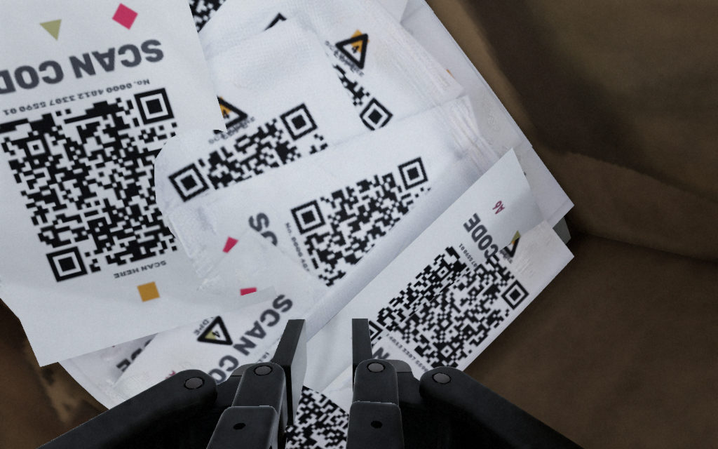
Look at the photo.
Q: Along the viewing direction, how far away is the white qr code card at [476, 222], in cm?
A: 19 centimetres
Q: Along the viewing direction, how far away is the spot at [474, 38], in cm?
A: 18 centimetres
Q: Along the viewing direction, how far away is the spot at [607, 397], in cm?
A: 17 centimetres
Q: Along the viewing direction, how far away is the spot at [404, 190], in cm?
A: 19 centimetres
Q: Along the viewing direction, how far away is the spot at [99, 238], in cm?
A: 16 centimetres
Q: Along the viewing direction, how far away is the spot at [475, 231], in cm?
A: 19 centimetres
